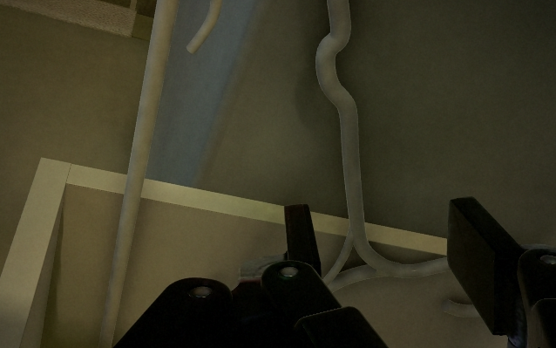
[request] depth from camera for the white coat hanger at (373, 268)
[reply] roughly 31.3cm
[request] Let me know the depth of the surface at (11, 320).
[reply] roughly 21.2cm
[request] Does the surface at (68, 304) fall at a range of less than 47cm from the camera? (Y/N)
[reply] Y
[request] Can you see whether the surface at (28, 96) or the surface at (288, 144) is farther from the camera?
[reply] the surface at (28, 96)
[request] how far away is the surface at (190, 263) from the camera in this shot
[reply] roughly 30.9cm
[request] In the actual world, the white coat hanger at (373, 268) is how far from the surface at (288, 144)?
[reply] roughly 8.7cm
[request] What is the depth value of the surface at (114, 39)?
[reply] roughly 103.7cm
[request] How long would a straight line from the surface at (11, 320) to the surface at (28, 96) be?
[reply] roughly 72.8cm
